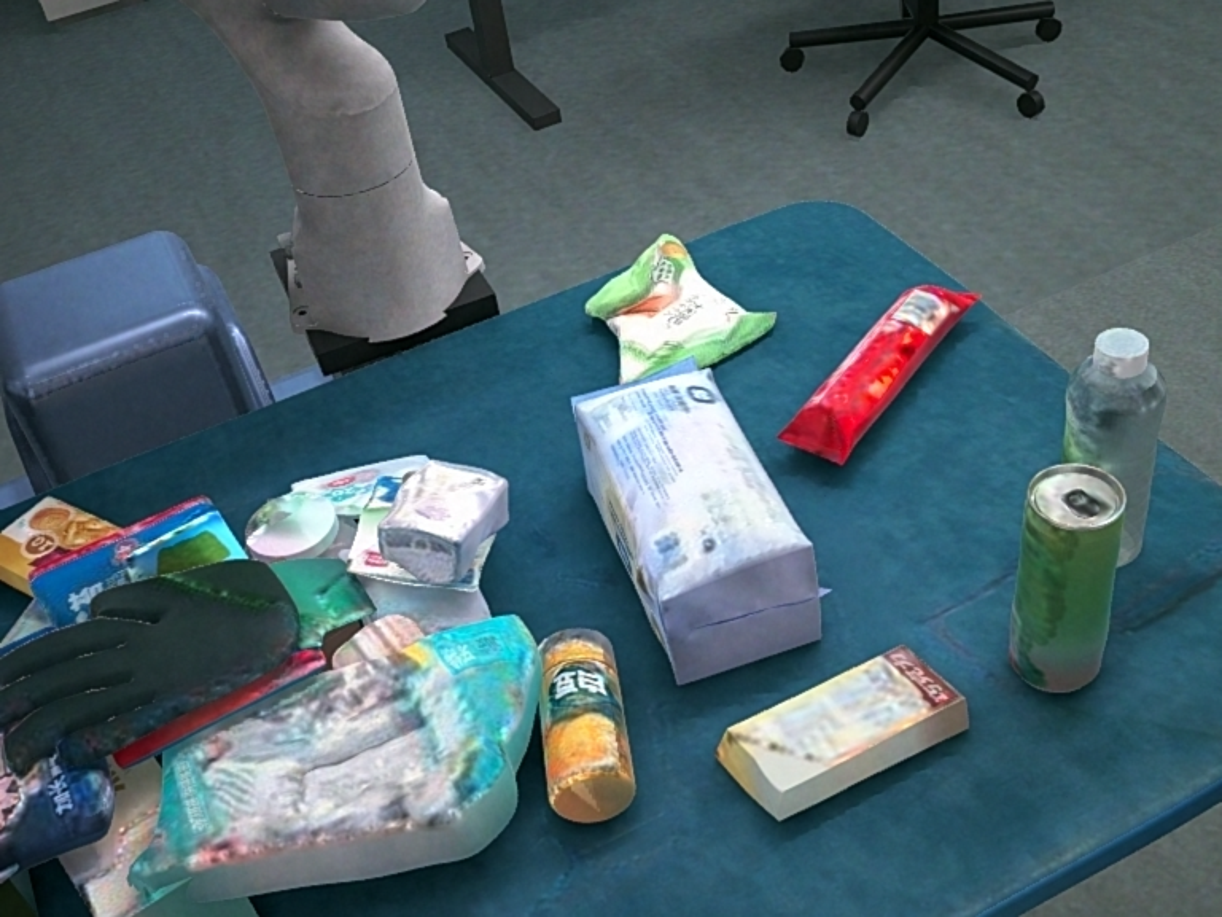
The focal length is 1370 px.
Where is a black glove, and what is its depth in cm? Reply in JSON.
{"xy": [136, 640], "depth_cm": 84.1}
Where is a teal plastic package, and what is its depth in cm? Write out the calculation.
Pixel: (400, 741)
Edges: (154, 832), (532, 721)
Apparent size = √((532 - 154)² + (832 - 721)²) = 394 px
Real size ≈ 22.2 cm
Distance from the camera = focal length × real size / apparent size = 1370 × 22.2 / 394 = 77.2 cm
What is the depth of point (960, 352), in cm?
113.0
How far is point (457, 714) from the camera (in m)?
0.820
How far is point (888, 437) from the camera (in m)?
1.064
